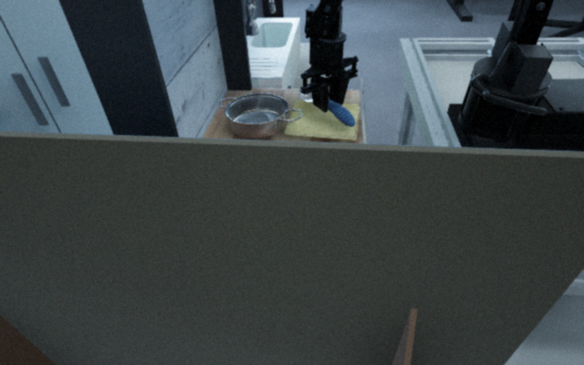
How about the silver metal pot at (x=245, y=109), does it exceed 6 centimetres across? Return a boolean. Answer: True
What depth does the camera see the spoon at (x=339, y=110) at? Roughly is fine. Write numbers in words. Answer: Fifty-five centimetres
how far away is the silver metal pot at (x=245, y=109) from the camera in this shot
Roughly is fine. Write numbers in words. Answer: Sixty-two centimetres
